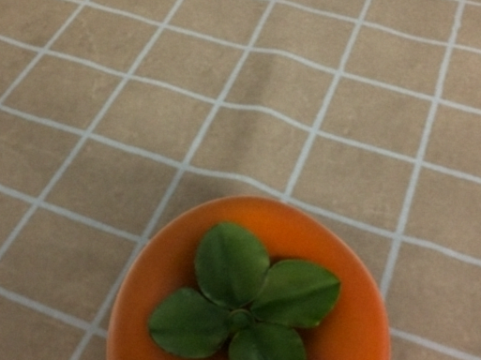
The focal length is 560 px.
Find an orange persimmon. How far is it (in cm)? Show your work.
Position in the image: (247, 337)
Edge pixels: (108, 337), (389, 337)
Size in pixels = 389 - 108 = 281 px
True size: about 7.6 cm
Depth = focal length * true size / size in pixels = 560 * 7.6 / 281 = 15.1 cm
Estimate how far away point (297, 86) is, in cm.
26.9
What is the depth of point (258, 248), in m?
0.158
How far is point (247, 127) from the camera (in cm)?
25.3
